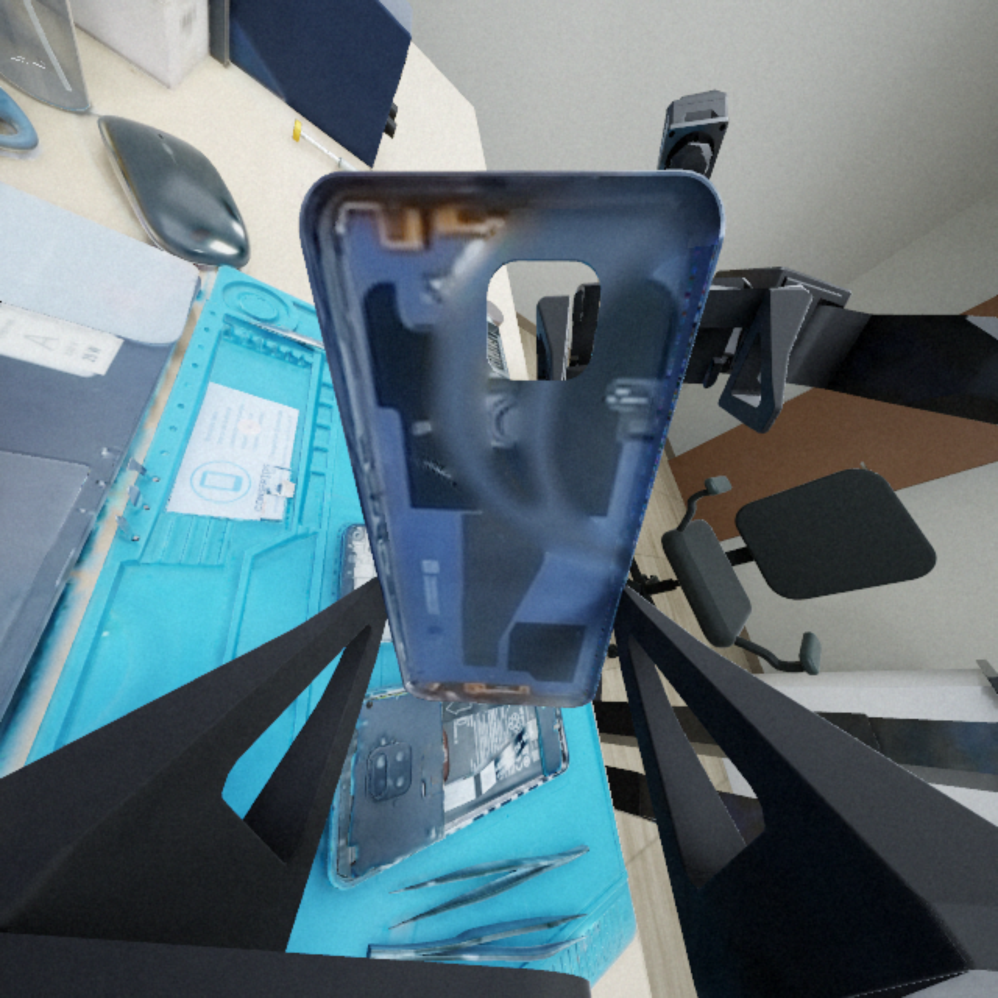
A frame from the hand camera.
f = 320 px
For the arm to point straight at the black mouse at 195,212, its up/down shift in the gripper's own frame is 0.143 m up.
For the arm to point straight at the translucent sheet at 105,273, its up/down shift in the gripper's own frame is 0.102 m up.
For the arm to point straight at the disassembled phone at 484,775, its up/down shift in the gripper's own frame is 0.155 m down.
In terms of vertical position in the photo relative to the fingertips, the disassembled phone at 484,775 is further down.
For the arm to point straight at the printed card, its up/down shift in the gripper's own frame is 0.011 m up.
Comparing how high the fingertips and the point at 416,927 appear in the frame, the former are higher.
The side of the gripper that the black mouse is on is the left.
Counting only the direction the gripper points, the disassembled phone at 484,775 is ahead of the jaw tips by 0.008 m.
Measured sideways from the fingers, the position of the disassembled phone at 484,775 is 0.009 m left.
